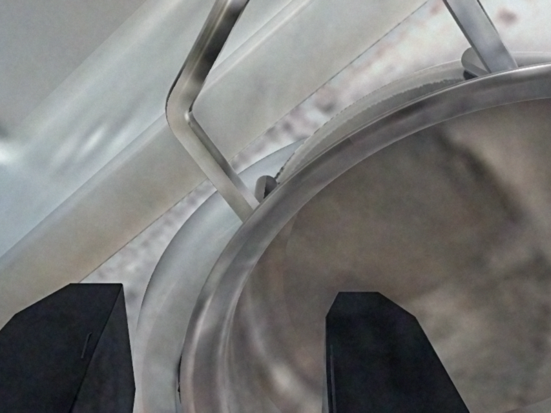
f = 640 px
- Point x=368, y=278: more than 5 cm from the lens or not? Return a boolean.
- True
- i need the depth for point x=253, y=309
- Approx. 11.7 cm.
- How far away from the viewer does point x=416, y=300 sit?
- Approx. 11.8 cm.
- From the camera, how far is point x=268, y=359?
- Approx. 12.2 cm.
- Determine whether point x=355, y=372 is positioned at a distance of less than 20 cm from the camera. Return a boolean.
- True
